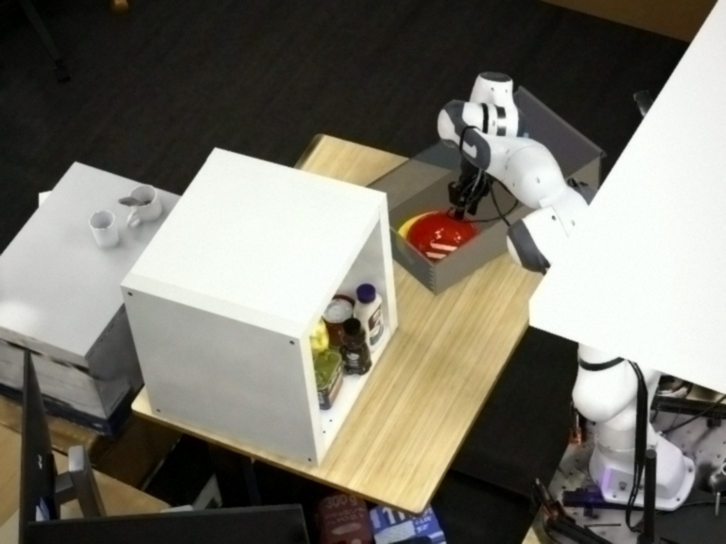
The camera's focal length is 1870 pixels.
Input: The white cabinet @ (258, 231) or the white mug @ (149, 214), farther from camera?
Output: The white mug
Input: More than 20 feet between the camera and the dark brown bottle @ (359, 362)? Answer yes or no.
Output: No
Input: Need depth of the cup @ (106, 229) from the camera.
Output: 14.1 feet
